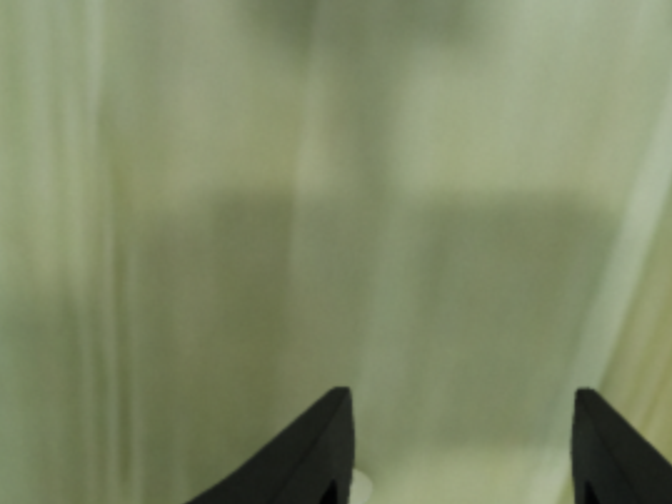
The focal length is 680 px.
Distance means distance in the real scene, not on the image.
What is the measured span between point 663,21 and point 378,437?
12.3cm

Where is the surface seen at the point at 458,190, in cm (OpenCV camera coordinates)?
(2.7, -1.3, 14.6)

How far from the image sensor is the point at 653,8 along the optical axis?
0.120 metres

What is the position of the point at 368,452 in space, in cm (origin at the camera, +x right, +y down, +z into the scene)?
(1.0, 5.3, 18.5)

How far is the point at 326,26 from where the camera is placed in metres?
0.135

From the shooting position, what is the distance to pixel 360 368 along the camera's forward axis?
17.2 centimetres

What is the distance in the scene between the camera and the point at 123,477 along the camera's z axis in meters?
0.202

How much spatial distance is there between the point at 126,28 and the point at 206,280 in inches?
2.25

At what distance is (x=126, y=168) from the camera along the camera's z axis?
158 mm

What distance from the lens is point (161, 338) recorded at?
178 millimetres

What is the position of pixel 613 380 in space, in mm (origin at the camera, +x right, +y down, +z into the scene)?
(70, 33, 161)

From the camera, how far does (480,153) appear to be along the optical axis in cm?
14.1

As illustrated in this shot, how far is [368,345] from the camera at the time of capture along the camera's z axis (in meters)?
0.169

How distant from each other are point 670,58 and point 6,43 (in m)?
0.132

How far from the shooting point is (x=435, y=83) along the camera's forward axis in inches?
5.34

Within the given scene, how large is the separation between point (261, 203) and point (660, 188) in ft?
0.288
